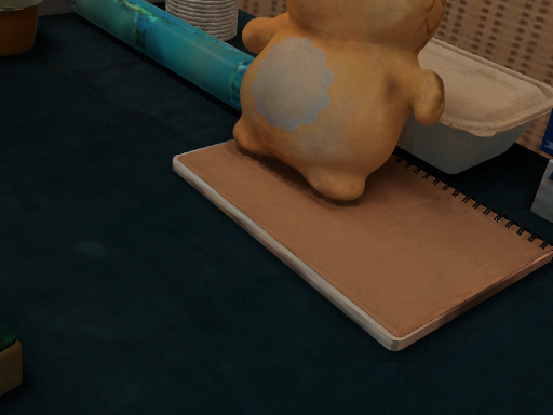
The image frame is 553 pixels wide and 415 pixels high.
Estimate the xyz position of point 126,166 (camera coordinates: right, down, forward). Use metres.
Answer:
(-0.104, -0.028, 0.482)

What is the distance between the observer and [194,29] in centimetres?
59.9

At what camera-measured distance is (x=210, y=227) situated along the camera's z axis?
0.43m

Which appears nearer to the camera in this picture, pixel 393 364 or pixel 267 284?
pixel 393 364

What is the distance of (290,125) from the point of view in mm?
438

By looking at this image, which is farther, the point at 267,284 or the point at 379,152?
the point at 379,152

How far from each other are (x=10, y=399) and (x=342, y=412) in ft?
0.49

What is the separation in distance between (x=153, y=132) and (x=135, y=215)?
4.44 inches

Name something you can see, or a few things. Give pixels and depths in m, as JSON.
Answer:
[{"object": "yellow plush toy", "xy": [325, 52], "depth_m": 0.424}, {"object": "brown notebook", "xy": [358, 254], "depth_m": 0.410}]

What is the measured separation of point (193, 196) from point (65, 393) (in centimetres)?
17.8

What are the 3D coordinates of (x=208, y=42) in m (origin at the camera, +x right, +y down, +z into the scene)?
(-0.056, -0.138, 0.579)

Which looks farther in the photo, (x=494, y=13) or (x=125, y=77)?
(x=494, y=13)

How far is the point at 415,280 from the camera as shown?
395mm

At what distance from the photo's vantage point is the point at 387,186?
48.0 cm

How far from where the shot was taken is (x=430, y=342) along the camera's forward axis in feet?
1.21

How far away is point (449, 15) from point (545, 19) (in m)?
0.15

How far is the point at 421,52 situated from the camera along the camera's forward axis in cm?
58.6

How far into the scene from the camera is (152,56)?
0.62m
